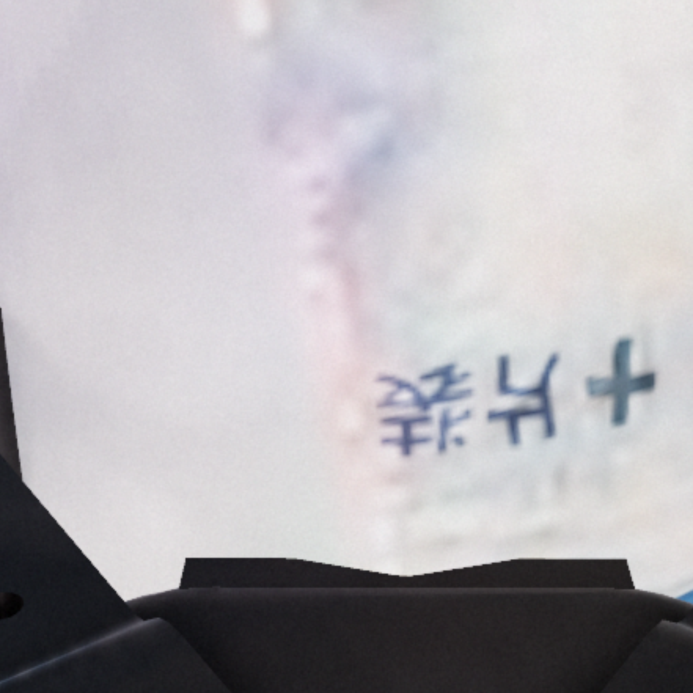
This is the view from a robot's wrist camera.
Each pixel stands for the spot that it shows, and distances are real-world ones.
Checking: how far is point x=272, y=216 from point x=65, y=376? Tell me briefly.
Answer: It's about 0.027 meters.
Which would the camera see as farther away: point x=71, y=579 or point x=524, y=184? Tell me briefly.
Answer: Point x=524, y=184 is further.
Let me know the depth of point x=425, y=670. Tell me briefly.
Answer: Somewhere near 0.081 meters.
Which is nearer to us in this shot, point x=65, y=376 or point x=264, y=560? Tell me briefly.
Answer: Point x=264, y=560 is in front.
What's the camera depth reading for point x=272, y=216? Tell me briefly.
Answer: It's roughly 0.117 meters from the lens.
